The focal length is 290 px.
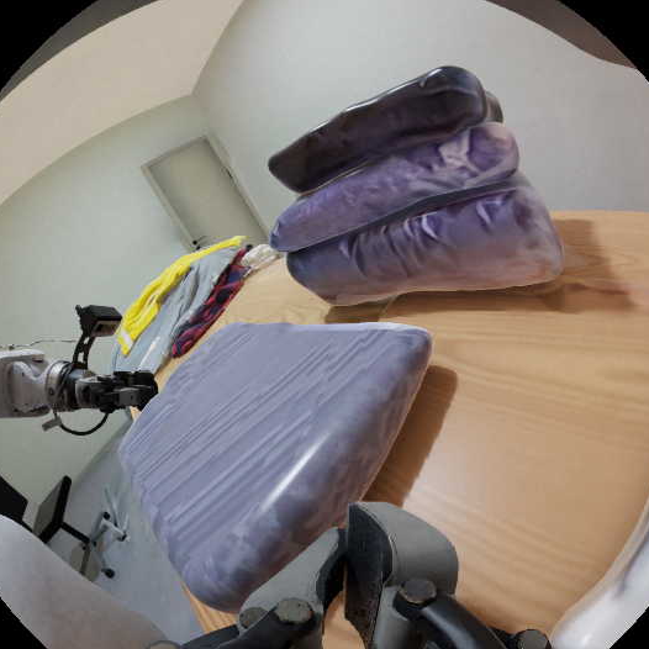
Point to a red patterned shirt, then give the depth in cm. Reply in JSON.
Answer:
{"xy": [235, 284], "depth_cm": 79.4}

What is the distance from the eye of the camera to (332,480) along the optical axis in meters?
0.116

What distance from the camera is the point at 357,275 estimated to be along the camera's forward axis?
299mm

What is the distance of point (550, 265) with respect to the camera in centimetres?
17.6

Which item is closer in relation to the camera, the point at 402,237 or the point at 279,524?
the point at 279,524

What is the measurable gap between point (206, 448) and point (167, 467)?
0.132 ft

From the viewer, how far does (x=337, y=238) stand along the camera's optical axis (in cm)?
29.7

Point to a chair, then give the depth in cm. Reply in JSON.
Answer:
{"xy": [54, 511], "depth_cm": 79.3}

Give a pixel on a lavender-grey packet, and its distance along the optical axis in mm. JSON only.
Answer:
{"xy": [288, 462], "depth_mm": 124}

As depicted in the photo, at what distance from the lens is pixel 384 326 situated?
0.198 m

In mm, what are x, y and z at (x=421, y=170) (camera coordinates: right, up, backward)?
(78, 127, -201)

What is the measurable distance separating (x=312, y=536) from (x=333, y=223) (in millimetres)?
258

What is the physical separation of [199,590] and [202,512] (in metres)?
0.043

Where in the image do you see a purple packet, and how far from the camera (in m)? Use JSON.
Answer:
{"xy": [473, 162], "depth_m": 0.177}

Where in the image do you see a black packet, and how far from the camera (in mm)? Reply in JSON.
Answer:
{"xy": [362, 131], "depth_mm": 204}

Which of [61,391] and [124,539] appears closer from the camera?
[61,391]

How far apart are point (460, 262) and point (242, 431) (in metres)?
0.215

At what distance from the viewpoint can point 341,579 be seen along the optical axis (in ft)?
0.215

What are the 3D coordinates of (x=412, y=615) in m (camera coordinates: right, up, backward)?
(0.017, -0.056, -0.033)

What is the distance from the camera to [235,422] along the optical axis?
0.177 meters

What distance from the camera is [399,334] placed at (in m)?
0.180

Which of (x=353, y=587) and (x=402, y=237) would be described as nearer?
(x=353, y=587)
